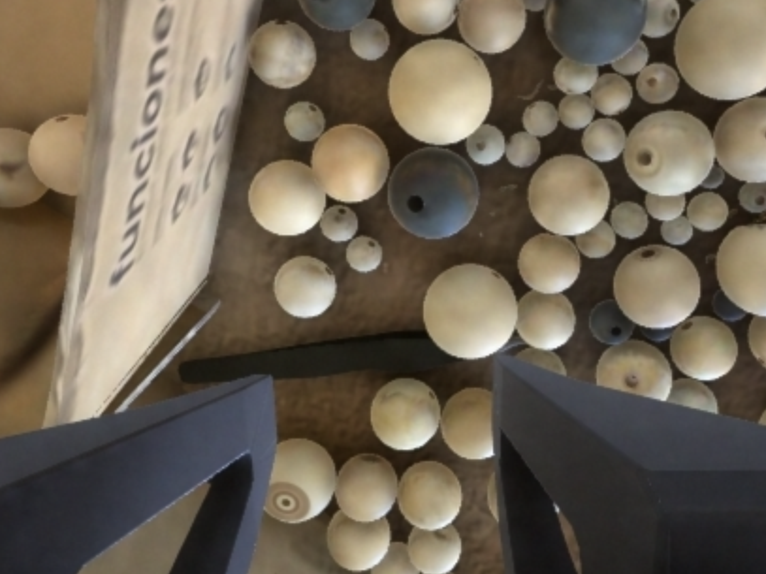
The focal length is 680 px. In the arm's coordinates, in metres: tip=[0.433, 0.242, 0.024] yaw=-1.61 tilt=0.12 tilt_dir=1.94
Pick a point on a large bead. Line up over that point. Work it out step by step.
Large bead: at (661, 168)
Spot straight below the gripper: (441, 227)
Gap right in the image ~ 0.061 m
Gap up in the image ~ 0.018 m
Image right, in the arm's axes = (cos(yaw), sin(yaw)) = (cos(-1.61), sin(-1.61)) = (-0.039, -0.999)
Image up, in the arm's axes = (-sin(yaw), cos(yaw)) = (0.999, -0.039)
Move = gap right * image right + gap up * image up = 0.061 * (-0.039, -0.999) + 0.018 * (0.999, -0.039) = (0.016, -0.062) m
Target = tip + move = (0.433, 0.242) + (0.016, -0.062) = (0.449, 0.180) m
Distance to move = sqrt(0.016**2 + (-0.062)**2) = 0.064 m
Lined up before moving (within 0.02 m)? 0.064 >= 0.02, so no
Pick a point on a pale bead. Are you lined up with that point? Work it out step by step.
Pale bead: at (431, 106)
Spot straight below the gripper: (441, 227)
Gap right in the image ~ -0.002 m
Gap up in the image ~ 0.036 m
Image right, in the arm's axes = (cos(yaw), sin(yaw)) = (cos(-1.61), sin(-1.61)) = (-0.039, -0.999)
Image up, in the arm's axes = (-sin(yaw), cos(yaw)) = (0.999, -0.039)
Move = gap right * image right + gap up * image up = -0.002 * (-0.039, -0.999) + 0.036 * (0.999, -0.039) = (0.036, 0.001) m
Target = tip + move = (0.433, 0.242) + (0.036, 0.001) = (0.469, 0.243) m
Distance to move = sqrt(0.036**2 + 0.001**2) = 0.036 m
Lined up (within 0.02 m)? 0.036 >= 0.02, so no
